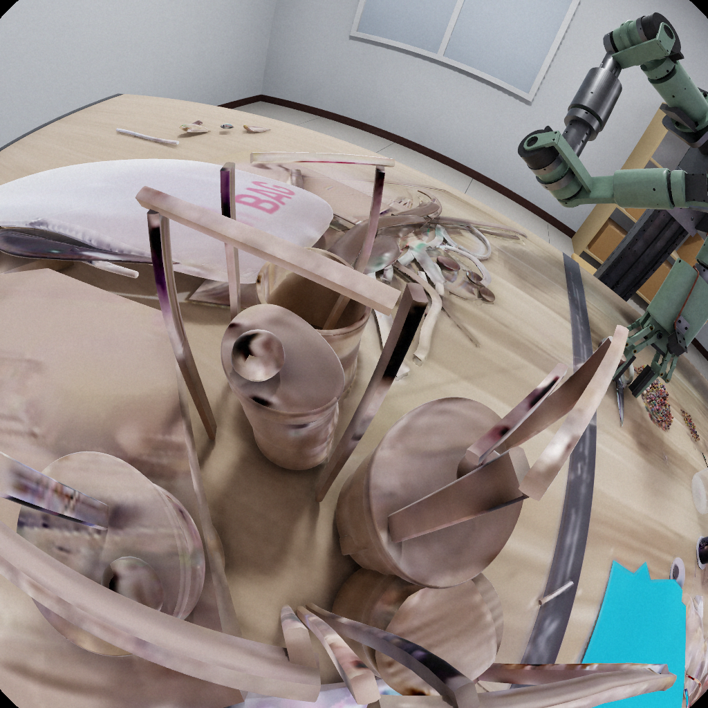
Question: Which of the point at <313, 382> and the point at <485, 487> is at the greater distance from the camera?
a: the point at <313, 382> b: the point at <485, 487>
Answer: a

Question: How far does the camera sit from the wooden bucket near <280, 388>?
a: 0.242 m b: 0.151 m c: 0.094 m
Answer: b

Question: How far into the scene is the point at <204, 220>, counting from the camera?
a: 0.092 m b: 0.057 m
Answer: a

Question: Estimate how far from the lens the point at <48, 178> is.
a: 0.415 m b: 0.265 m
Answer: b

Question: how far between the wooden bucket near <280, 388> and the point at <485, 487>
a: 0.101 m b: 0.052 m c: 0.027 m
Answer: a

Question: Range to the point at <404, 673>?
a: 0.023 m b: 0.011 m c: 0.049 m d: 0.104 m
Answer: d

Question: Estimate the camera's range to the point at <203, 684>.
a: 0.171 m b: 0.096 m c: 0.054 m
Answer: b

Question: If I'm looking through this camera, how far away is the point at <174, 203>?
a: 0.054 m b: 0.094 m
Answer: b

